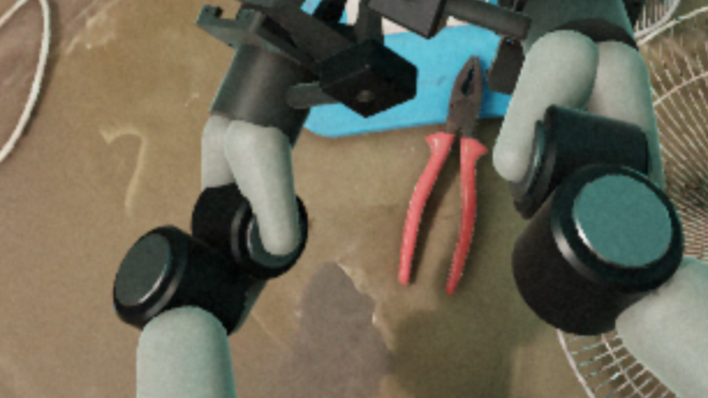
Out of point 276,114 and the red handled pliers at 463,107, the one further from the camera is the red handled pliers at 463,107.
Point 93,61 is at a depth of 4.4 ft.
The z-distance from the camera to point 540,158 is 2.5 ft.
The direct distance between point 540,158 and the red handled pliers at 463,107 works out to 1.7 ft.
The depth at point 52,209 is 4.3 ft.
